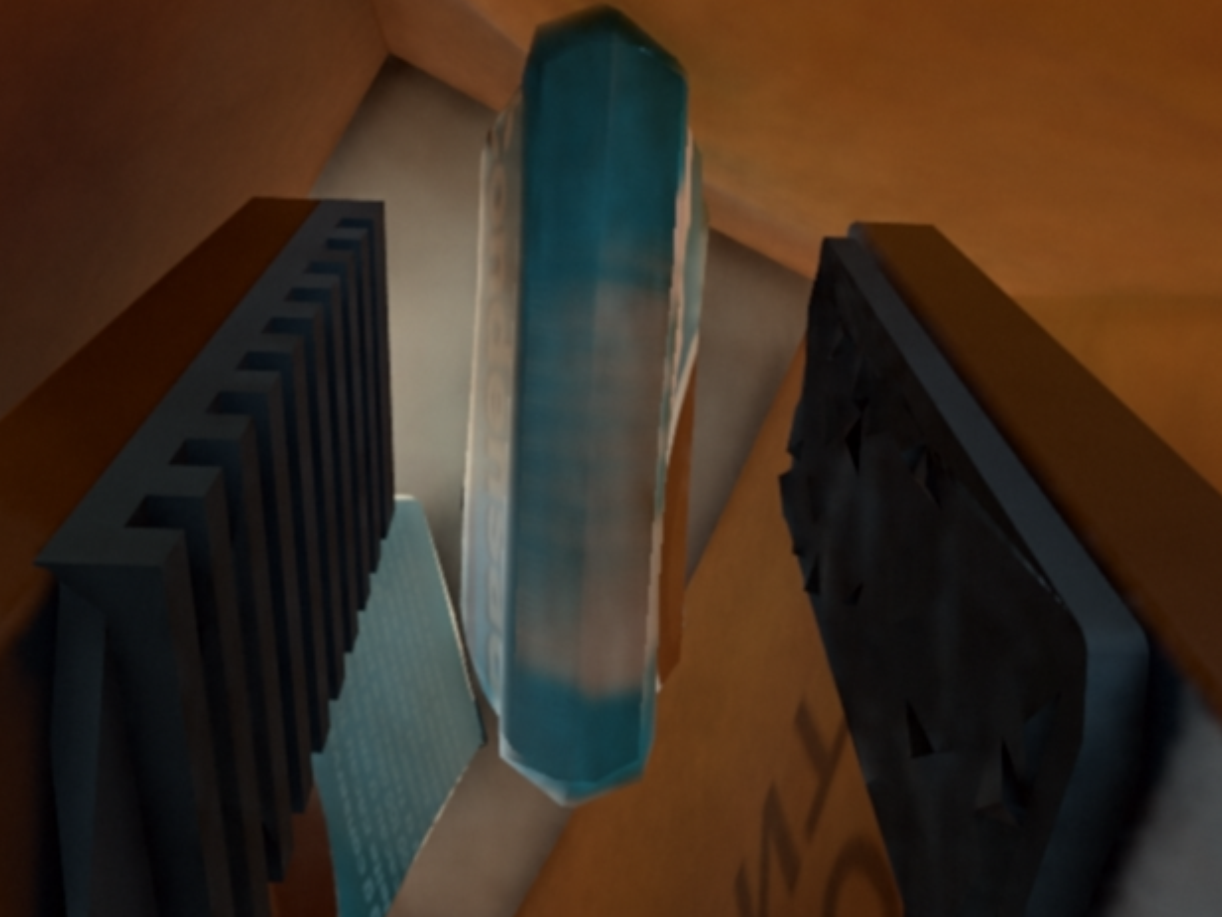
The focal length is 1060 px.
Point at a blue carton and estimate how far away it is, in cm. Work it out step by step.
Location: (619, 133)
Endpoints: (559, 805), (606, 4)
Size in pixels = √((606 - 559)² + (805 - 4)²) = 802 px
Physical size ≈ 8.1 cm
Depth = focal length × physical size / size in pixels = 1060 × 8.1 / 802 = 10.7 cm
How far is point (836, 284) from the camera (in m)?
0.07
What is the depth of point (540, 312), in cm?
10.3
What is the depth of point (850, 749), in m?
0.15
